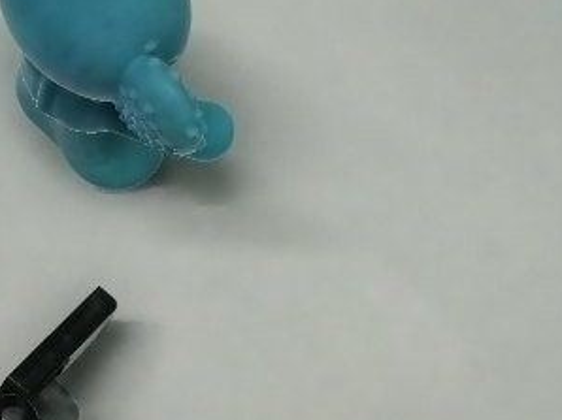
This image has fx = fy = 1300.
### How far does the light blue toy near column 80, row 38 lie from the point of view of this shot (m)? No need to be exact. Answer in JSON.
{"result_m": 0.26}

### What's the camera's distance to point column 478, row 202 (m)? No need to be exact. Answer in JSON.
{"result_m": 0.35}

### what depth is point column 142, row 353 at
Answer in m. No need to be exact. Answer in JSON.
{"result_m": 0.33}

